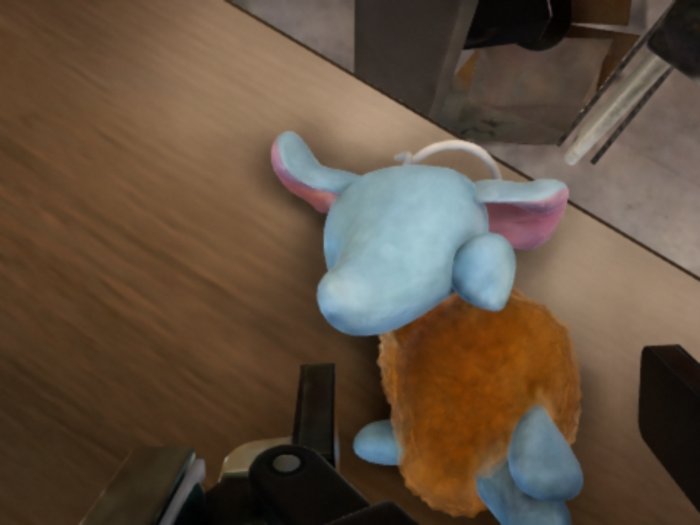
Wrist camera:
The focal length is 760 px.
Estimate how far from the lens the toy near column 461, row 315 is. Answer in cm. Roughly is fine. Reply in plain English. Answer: The toy near column 461, row 315 is at a depth of 16 cm.
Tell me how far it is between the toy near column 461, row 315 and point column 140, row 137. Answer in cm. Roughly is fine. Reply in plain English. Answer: Taking depth into account, the toy near column 461, row 315 and point column 140, row 137 are 10 cm apart.
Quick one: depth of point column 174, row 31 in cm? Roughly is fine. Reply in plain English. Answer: Point column 174, row 31 has a depth from the camera of 20 cm.
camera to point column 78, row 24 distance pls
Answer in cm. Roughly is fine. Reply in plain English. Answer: The camera is separated from point column 78, row 24 by 20 cm.
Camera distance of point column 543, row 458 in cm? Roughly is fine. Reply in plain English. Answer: The distance between the lens and point column 543, row 458 is 13 cm.
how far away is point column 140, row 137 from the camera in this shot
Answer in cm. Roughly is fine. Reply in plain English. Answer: The depth of point column 140, row 137 is 19 cm.
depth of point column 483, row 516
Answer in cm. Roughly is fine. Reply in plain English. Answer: Point column 483, row 516 is at a depth of 18 cm.
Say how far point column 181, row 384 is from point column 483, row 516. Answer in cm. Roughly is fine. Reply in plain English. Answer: The distance from point column 181, row 384 to point column 483, row 516 is 8 cm.
